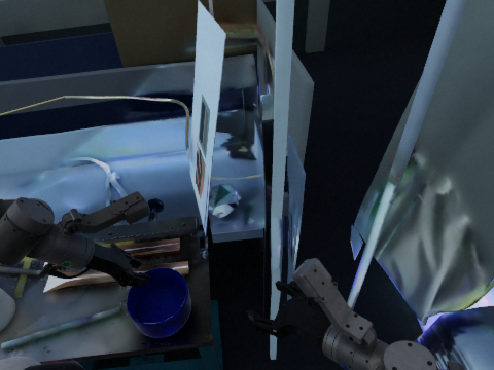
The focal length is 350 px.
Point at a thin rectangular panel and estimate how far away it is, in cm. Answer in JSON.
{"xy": [203, 149], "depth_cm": 66.3}
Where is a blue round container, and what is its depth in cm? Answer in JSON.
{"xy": [155, 316], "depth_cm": 68.8}
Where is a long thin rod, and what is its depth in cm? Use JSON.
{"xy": [22, 272], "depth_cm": 79.2}
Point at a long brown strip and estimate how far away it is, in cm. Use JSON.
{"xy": [140, 251], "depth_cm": 79.8}
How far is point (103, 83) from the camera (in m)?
1.218
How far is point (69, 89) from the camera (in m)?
1.225
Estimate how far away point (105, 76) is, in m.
1.201
